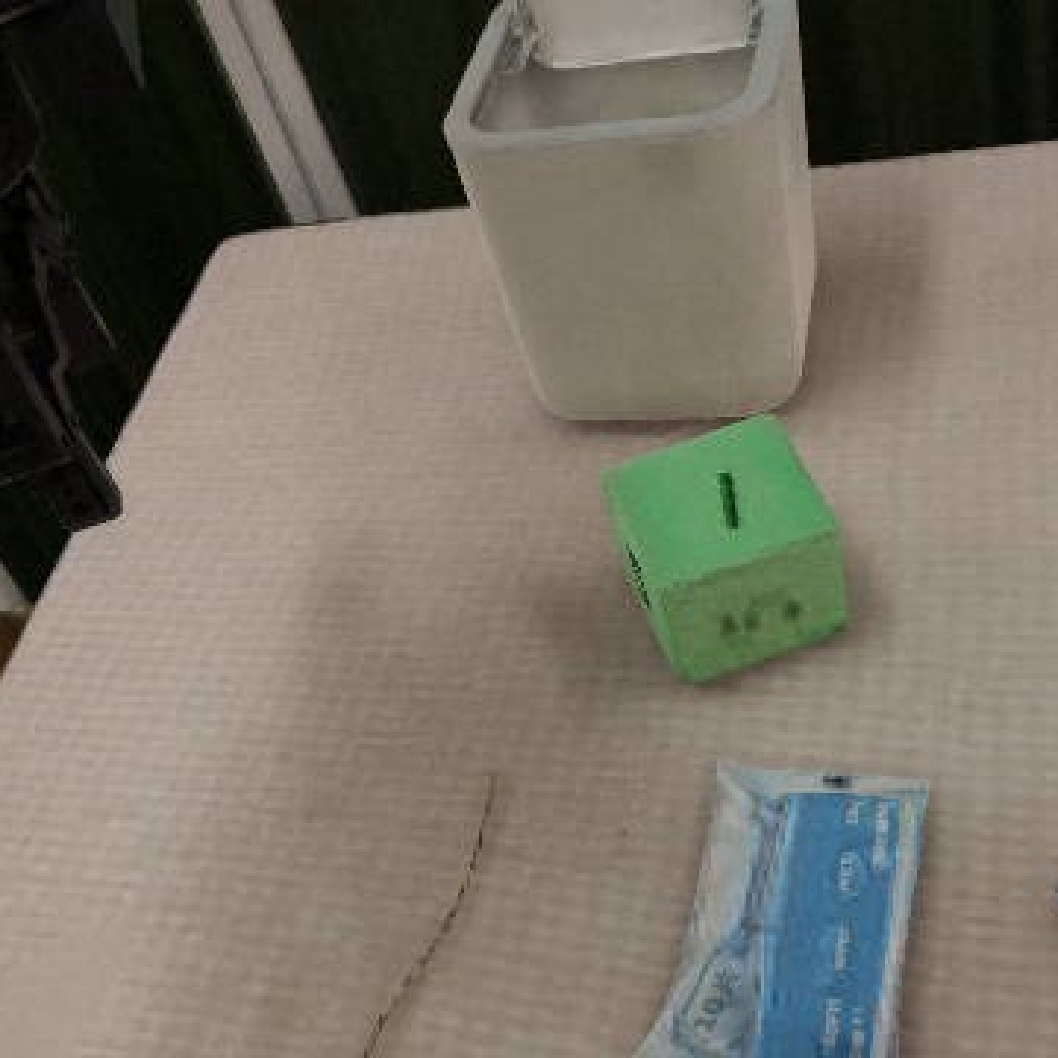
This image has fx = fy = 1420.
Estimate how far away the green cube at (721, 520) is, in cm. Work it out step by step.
Physical size ≈ 9.4 cm
Endpoints: (692, 438), (769, 657)
Size in the image = √((769 − 692)² + (657 − 438)²) = 232 px
Distance = focal length × physical size / size in the image = 1420 × 9.4 / 232 = 57.5 cm
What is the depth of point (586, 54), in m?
0.672
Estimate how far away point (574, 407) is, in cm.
69.2
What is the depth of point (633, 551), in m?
0.565
